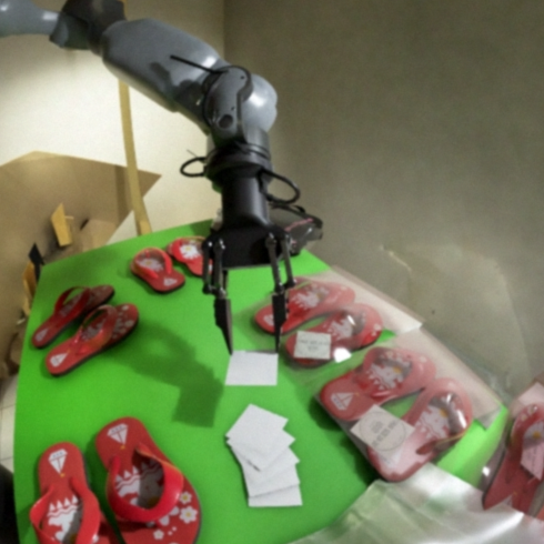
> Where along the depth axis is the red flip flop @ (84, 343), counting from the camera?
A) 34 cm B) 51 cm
A)
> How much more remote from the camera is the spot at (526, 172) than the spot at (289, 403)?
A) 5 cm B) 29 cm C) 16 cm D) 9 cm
C)
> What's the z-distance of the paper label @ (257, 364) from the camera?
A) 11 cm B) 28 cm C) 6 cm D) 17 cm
B)
